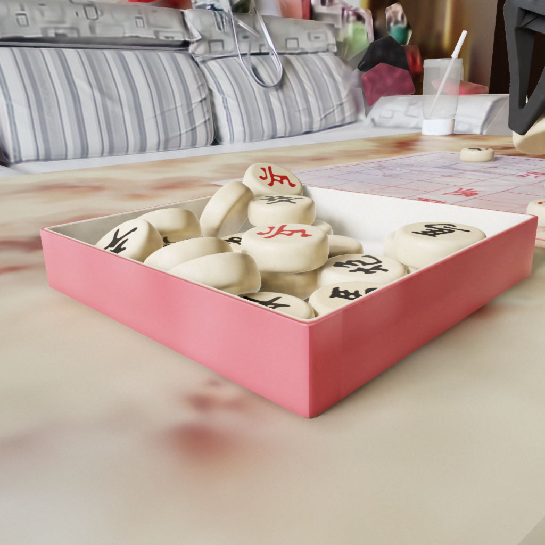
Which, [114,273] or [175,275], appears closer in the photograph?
[175,275]

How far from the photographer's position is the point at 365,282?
0.833ft

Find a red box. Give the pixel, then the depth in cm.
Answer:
[346, 358], 18.9 cm

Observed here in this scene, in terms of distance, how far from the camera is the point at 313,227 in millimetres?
291

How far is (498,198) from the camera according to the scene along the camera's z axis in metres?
0.511

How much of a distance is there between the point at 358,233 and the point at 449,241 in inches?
5.35

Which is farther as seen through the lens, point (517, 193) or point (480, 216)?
point (517, 193)

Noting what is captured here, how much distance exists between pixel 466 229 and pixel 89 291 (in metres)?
0.196

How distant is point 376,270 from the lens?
0.887ft

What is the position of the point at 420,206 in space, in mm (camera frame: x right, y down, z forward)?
(96, -43, 353)

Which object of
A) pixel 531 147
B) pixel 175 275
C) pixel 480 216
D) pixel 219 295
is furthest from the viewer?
pixel 531 147

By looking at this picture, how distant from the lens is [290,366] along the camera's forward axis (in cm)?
18.1

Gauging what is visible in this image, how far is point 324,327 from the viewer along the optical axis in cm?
17.6

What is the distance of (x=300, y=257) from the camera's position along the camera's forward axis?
0.264 metres

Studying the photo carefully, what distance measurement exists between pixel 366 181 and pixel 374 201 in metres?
0.255

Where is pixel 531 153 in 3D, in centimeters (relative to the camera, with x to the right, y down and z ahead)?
(17.9, -8.2, 37.3)

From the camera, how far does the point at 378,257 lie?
0.954ft

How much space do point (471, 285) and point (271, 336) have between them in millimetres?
120
